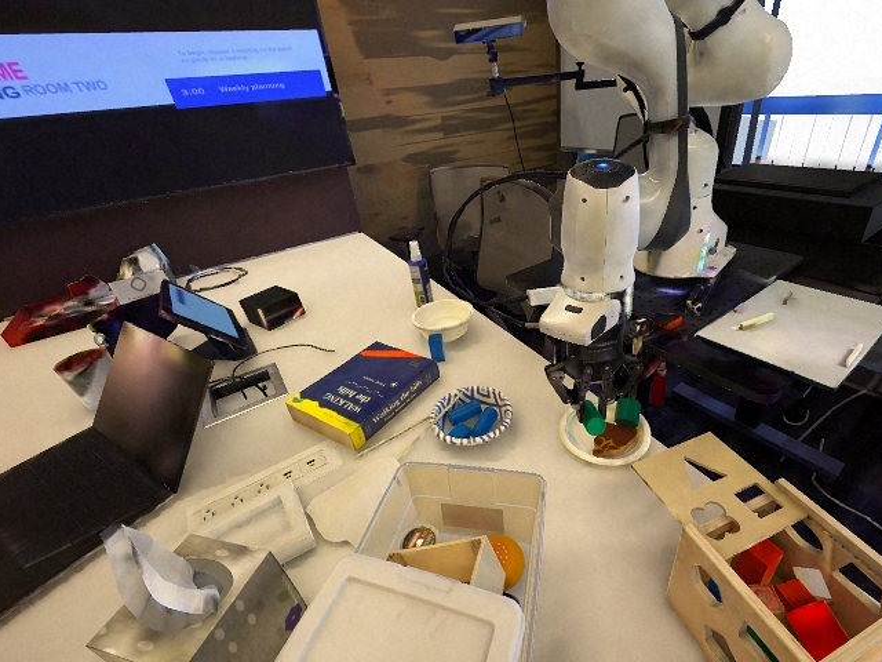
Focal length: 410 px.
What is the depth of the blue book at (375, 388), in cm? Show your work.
Real size: about 25.2 cm
Endpoints: (314, 430), (423, 357)
Apparent size = sqrt((423 - 314)^2 + (430 - 357)^2) = 131 px
Distance from the camera = focal length * real size / apparent size = 410 * 25.2 / 131 = 78.9 cm
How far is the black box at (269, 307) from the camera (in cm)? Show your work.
Real size: about 15.5 cm
Endpoints: (248, 318), (297, 294)
Apparent size = sqrt((297 - 248)^2 + (318 - 294)^2) = 55 px
Distance from the camera = focal length * real size / apparent size = 410 * 15.5 / 55 = 115.5 cm
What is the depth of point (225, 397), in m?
0.941
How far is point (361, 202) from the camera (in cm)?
214.7
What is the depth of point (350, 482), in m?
0.647
